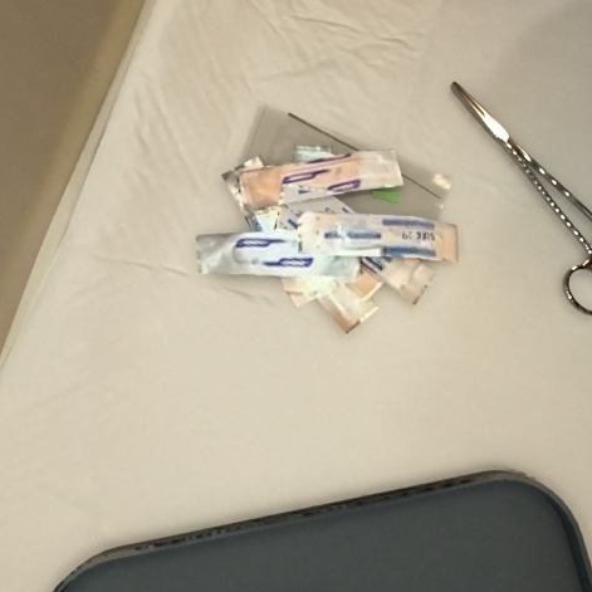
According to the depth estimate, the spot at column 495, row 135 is twenty-five centimetres from the camera.
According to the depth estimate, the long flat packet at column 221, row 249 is twenty-three centimetres from the camera.
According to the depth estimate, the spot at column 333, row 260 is twenty-three centimetres from the camera.
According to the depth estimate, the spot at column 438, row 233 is twenty-three centimetres from the camera.
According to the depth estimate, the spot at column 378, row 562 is nineteen centimetres from the camera.
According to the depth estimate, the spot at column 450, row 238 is twenty-four centimetres from the camera.
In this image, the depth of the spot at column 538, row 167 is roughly twenty-five centimetres.
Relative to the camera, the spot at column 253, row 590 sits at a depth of eighteen centimetres.
